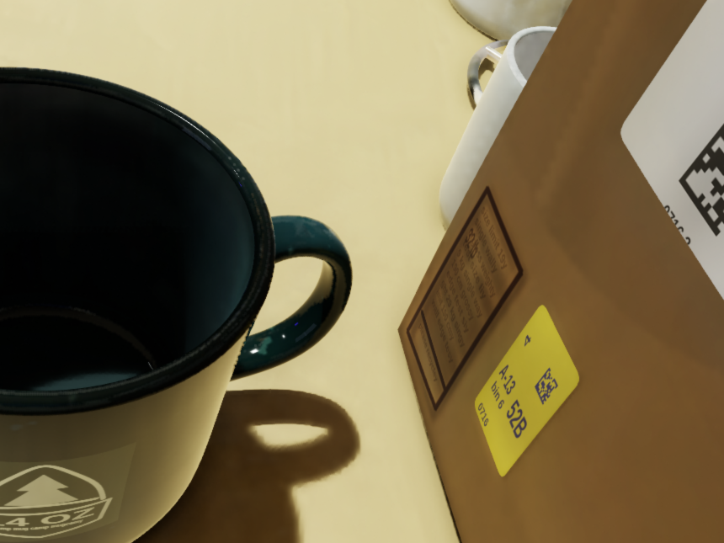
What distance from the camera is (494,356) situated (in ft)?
0.783

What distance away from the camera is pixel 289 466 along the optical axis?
259 millimetres

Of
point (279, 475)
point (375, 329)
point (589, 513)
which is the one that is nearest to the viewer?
point (589, 513)

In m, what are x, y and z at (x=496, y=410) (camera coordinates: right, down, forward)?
(0.040, 0.041, 0.236)

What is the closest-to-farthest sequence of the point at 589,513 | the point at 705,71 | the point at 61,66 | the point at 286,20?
the point at 705,71 → the point at 589,513 → the point at 61,66 → the point at 286,20

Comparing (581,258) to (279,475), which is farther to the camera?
(279,475)

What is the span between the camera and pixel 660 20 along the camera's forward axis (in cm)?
17.8

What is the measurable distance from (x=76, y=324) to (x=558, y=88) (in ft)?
0.554

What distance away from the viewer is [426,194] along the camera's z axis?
375 mm

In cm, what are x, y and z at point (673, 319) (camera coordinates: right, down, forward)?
(6.7, 1.0, 17.0)

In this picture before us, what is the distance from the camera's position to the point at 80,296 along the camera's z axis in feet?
0.869

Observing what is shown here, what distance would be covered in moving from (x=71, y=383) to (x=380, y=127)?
0.683 feet

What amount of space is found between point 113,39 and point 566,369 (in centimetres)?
27.7

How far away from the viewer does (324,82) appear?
0.409m

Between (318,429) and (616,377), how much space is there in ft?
0.385

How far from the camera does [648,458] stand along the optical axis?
176mm

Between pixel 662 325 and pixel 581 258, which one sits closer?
pixel 662 325

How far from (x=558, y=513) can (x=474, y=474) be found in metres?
0.046

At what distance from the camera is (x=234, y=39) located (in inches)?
16.09

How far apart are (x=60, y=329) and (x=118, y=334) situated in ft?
0.059

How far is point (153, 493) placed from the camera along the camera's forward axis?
204 millimetres

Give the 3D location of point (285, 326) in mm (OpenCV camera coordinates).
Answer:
(-25, 18, 258)

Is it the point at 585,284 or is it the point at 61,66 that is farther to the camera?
the point at 61,66
